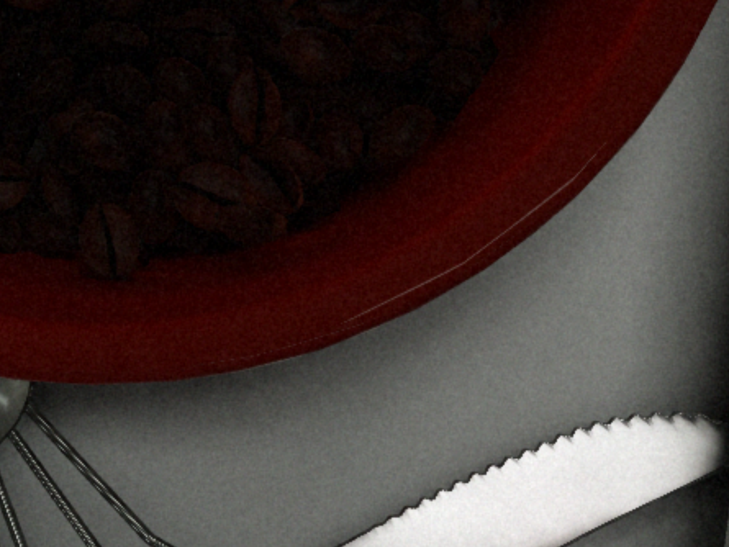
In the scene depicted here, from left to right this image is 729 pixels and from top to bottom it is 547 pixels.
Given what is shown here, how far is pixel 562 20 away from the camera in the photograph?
16.3 cm

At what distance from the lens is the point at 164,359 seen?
0.132 metres

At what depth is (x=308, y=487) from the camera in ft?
0.604

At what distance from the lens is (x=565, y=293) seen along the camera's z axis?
7.41 inches

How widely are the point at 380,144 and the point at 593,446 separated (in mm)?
57

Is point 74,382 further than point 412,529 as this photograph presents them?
No

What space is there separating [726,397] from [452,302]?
0.146ft

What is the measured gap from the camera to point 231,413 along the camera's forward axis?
0.613ft

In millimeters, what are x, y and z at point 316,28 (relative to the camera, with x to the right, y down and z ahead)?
(-7, -36, 169)

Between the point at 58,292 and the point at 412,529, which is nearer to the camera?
the point at 58,292

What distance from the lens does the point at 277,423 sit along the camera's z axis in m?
0.186

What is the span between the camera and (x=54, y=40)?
0.186 m

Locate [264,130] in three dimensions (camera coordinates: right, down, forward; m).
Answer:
(-0.014, -0.021, 0.165)

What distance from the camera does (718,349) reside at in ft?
0.608

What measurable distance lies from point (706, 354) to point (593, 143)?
6.5 cm

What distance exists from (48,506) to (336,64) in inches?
3.32

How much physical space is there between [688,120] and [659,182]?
12 millimetres

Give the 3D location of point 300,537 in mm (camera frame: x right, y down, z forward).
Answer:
(-10, 41, 183)

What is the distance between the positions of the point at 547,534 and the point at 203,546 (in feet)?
0.175

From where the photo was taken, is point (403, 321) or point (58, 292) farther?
point (403, 321)

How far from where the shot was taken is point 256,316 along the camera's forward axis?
0.133 metres
